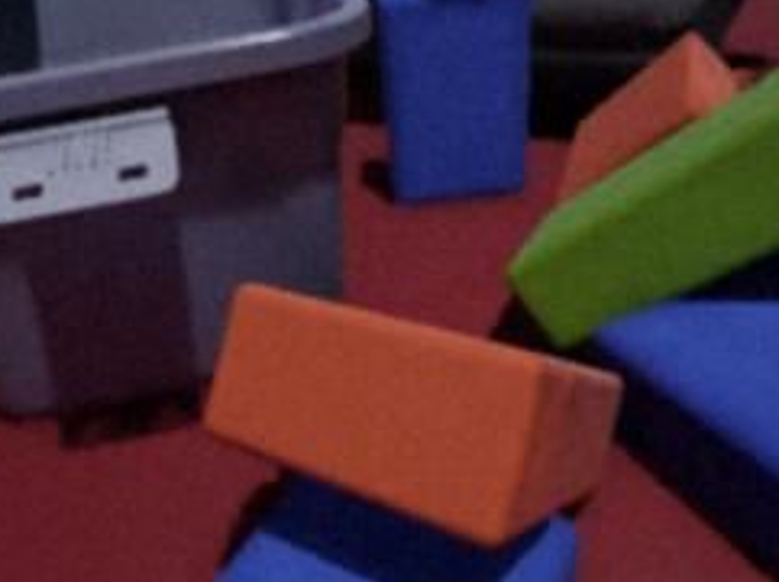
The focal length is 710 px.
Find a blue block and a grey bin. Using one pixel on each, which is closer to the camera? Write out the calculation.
Blue block: at (441, 127), depth ≈ 75.7 cm
Grey bin: at (72, 227), depth ≈ 47.3 cm
Comparison: 47.3 < 75.7
Closer: grey bin
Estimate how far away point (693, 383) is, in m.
0.410
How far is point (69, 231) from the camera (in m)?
0.474
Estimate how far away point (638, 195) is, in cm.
45.8
